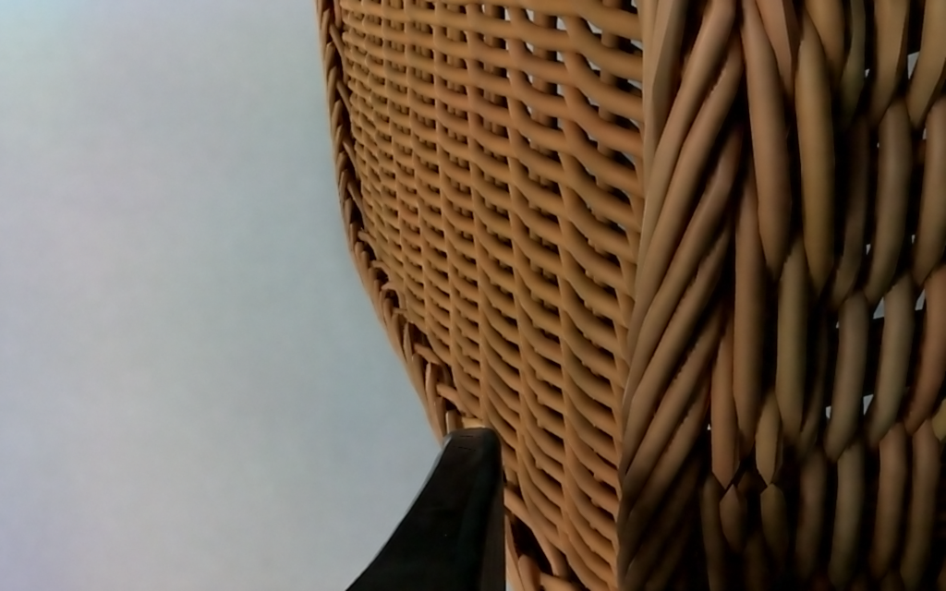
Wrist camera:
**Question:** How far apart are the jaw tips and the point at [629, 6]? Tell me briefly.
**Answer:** Roughly 7.0 centimeters.

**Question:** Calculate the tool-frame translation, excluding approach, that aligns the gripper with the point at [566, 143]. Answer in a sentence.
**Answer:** Move 3.9 centimeters left and 3.0 centimeters up.

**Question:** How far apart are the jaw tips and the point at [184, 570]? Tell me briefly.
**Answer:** Roughly 30.8 centimeters.

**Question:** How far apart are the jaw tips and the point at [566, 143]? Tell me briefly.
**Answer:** Roughly 6.7 centimeters.

